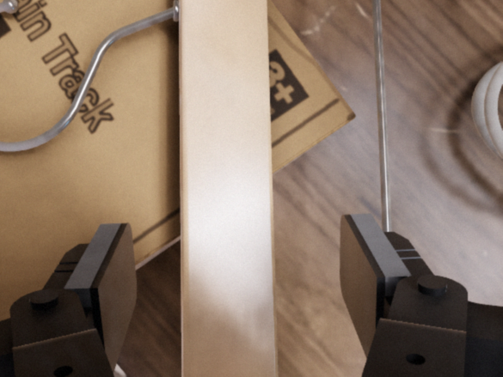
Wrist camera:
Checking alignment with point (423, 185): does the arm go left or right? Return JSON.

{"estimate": "right"}

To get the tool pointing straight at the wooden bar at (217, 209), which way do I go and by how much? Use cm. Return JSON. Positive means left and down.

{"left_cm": 0.5, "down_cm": -0.1}

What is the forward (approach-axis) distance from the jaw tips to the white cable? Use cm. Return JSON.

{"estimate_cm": 12.4}

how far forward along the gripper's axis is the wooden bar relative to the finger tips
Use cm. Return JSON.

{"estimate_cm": 3.2}

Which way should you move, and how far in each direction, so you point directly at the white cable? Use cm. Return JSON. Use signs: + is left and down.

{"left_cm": -10.7, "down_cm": -2.3}

